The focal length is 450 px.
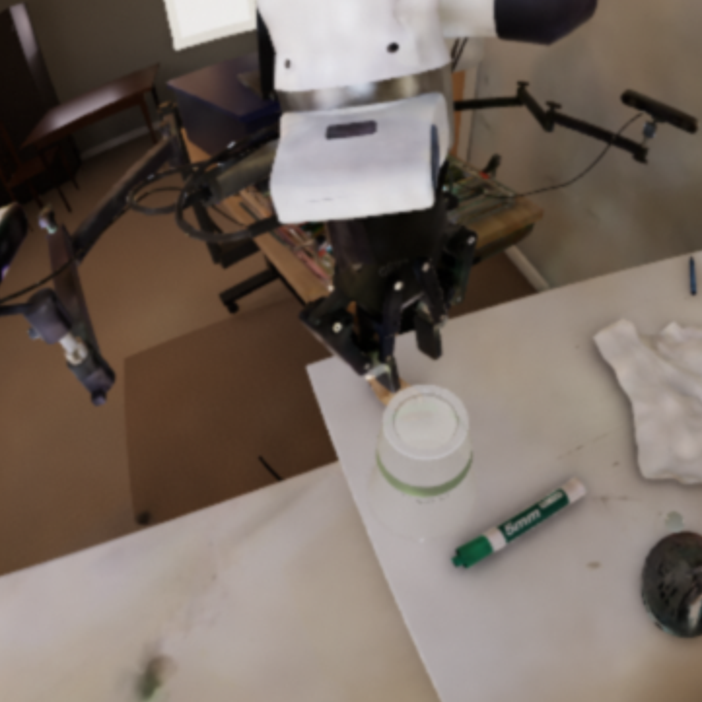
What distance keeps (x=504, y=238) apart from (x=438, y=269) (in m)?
0.714

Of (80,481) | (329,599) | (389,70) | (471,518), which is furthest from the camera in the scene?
(80,481)

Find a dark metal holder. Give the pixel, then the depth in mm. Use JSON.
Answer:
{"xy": [689, 605], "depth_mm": 236}

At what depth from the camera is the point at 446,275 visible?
0.337 metres

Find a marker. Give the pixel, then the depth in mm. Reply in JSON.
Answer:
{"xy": [512, 531], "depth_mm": 302}

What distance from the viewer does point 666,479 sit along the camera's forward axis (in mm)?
321

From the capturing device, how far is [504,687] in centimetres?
24.3

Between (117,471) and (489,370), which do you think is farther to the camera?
(117,471)

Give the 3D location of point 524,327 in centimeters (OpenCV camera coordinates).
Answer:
(17.9, -2.7, 44.7)

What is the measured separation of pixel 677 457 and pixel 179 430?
168.7 cm

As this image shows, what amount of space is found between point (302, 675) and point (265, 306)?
5.732ft

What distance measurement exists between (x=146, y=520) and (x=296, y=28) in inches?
65.63

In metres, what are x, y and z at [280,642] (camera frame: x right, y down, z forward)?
(-0.096, 0.346, 0.463)

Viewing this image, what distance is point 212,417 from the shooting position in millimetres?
1708

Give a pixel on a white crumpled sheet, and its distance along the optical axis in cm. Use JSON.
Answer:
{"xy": [687, 432], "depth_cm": 33.5}

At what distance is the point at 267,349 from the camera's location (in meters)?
1.889

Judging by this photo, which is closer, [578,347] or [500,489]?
[500,489]

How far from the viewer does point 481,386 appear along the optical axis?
1.337ft

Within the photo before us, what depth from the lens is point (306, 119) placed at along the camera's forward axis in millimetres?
185

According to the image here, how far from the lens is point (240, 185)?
0.257 meters
